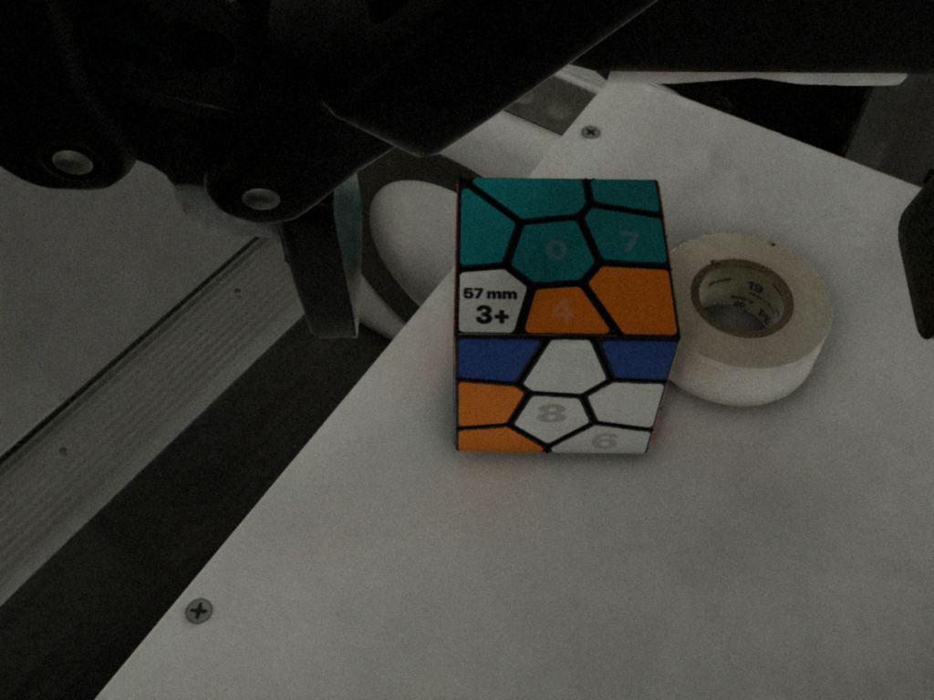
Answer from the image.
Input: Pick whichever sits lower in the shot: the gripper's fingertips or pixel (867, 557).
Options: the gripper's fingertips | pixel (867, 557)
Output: pixel (867, 557)
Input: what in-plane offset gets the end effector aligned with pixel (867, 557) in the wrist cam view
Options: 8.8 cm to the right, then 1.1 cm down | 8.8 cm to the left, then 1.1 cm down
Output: 8.8 cm to the right, then 1.1 cm down
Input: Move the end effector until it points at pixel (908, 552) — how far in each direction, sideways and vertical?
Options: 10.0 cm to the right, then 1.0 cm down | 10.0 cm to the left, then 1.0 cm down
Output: 10.0 cm to the right, then 1.0 cm down
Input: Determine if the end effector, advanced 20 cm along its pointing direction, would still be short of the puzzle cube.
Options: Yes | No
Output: No
